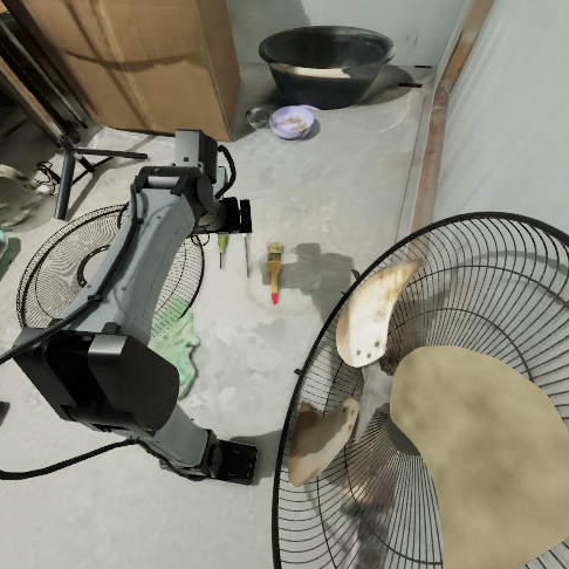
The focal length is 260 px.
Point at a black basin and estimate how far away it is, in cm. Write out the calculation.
Position in the image: (320, 81)
Edge pixels: (269, 67), (381, 67)
Span in the image = 381 - 269 = 112 px
Physical span ≈ 42.2 cm
Depth = focal length · physical span / span in the image = 260 · 42.2 / 112 = 98.0 cm
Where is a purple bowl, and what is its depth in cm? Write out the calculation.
Position in the image: (282, 125)
Edge pixels: (269, 123), (312, 123)
Span in the image = 312 - 269 = 43 px
Physical span ≈ 16.7 cm
Depth = focal length · physical span / span in the image = 260 · 16.7 / 43 = 101.0 cm
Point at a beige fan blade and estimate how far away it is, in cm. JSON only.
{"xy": [472, 422], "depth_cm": 26.2}
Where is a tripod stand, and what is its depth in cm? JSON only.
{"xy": [67, 172], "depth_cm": 87.0}
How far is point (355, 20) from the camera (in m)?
1.099
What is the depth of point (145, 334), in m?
0.248
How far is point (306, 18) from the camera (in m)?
1.114
